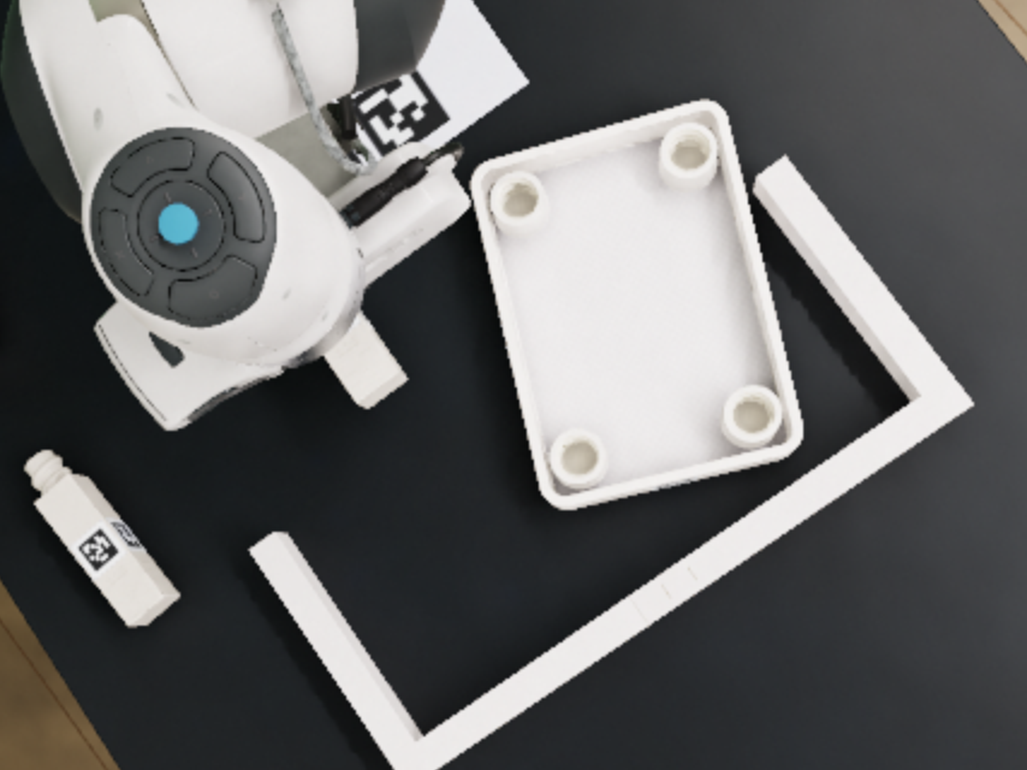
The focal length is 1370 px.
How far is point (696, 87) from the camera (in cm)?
81.5
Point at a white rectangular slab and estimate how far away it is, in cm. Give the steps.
Pixel: (568, 239)
Endpoints: (591, 131), (678, 483)
Apparent size = sqrt((678 - 591)^2 + (483 - 131)^2) = 363 px
Physical size ≈ 21.2 cm
Distance from the camera = focal length * physical size / apparent size = 1370 * 21.2 / 363 = 80.0 cm
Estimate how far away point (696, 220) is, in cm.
80.6
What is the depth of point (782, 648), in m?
0.797
